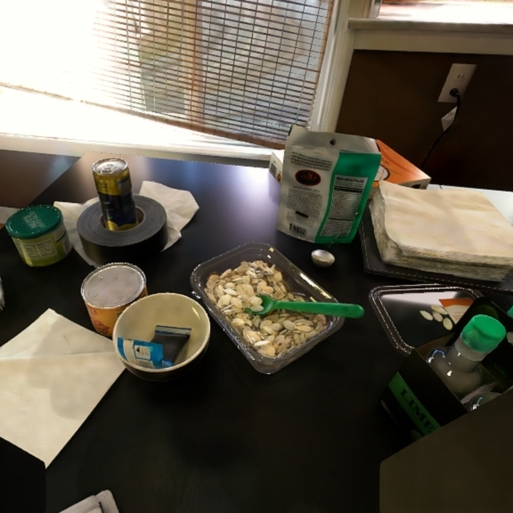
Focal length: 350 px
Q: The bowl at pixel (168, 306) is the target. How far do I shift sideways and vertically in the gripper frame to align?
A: In the gripper's frame, pointing the fingers straight at the bowl at pixel (168, 306) calls for a shift of 6.2 centimeters left and 2.3 centimeters down.
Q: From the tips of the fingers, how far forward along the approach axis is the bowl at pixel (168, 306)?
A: Close to 38.6 centimeters.
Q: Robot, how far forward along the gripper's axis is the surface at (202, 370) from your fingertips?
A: 36.6 centimeters along the approach axis.
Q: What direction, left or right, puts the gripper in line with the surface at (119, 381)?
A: Confirmed: left.
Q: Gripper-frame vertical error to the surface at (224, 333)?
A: The up/down offset of the surface at (224, 333) from the tool axis, in gripper coordinates, is 6.4 centimeters down.
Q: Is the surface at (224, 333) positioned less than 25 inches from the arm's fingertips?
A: yes
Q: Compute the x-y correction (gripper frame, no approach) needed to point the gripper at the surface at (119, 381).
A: To line the gripper up with the surface at (119, 381) in its own frame, it should move 11.9 centimeters left and 11.0 centimeters down.
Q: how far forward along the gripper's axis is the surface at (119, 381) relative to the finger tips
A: 35.3 centimeters or so.
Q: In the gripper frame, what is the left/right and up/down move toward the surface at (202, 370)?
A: To line the gripper up with the surface at (202, 370) in its own frame, it should move 1.7 centimeters left and 10.0 centimeters down.
